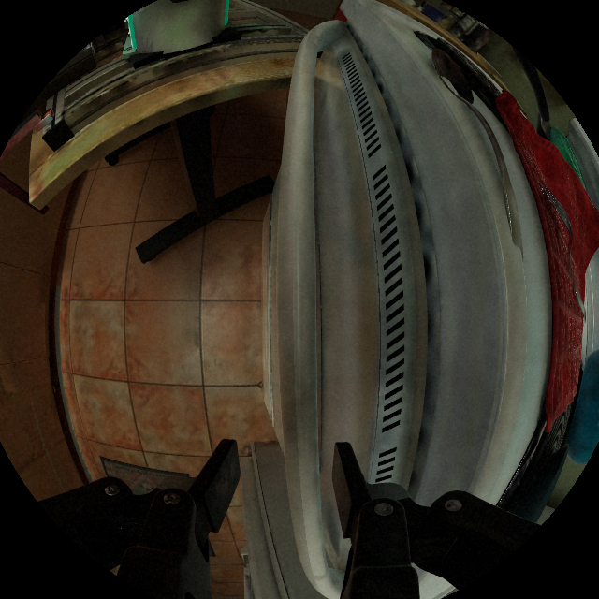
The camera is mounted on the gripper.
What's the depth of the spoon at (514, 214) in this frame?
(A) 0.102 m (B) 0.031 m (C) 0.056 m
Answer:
(C)
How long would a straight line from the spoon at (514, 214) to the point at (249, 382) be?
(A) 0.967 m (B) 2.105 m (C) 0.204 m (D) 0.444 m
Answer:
(A)
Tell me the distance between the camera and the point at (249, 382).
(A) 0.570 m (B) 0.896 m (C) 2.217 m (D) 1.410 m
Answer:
(B)
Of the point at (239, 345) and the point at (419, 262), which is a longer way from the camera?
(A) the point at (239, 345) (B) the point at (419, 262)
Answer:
(A)
